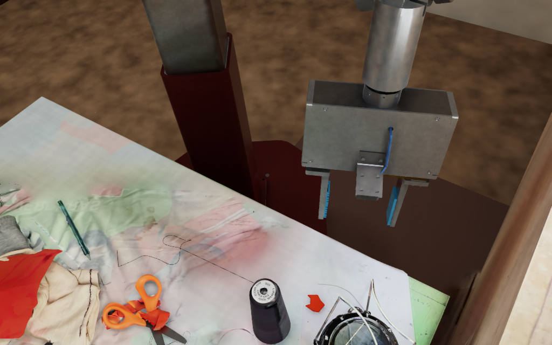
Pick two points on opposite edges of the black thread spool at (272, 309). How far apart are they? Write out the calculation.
Physical span ≈ 4.3 cm
Edge pixels: (251, 316), (285, 305)
Span in the image = √((285 − 251)² + (316 − 305)²) = 36 px
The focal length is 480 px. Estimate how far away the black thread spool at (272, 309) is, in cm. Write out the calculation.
Depth = focal length × physical span / span in the image = 480 × 4.3 / 36 = 57.3 cm
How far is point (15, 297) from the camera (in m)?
0.65
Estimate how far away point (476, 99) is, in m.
2.04
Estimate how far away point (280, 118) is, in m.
2.06
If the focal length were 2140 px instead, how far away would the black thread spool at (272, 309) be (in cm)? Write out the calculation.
Depth = focal length × physical span / span in the image = 2140 × 4.3 / 36 = 255.6 cm
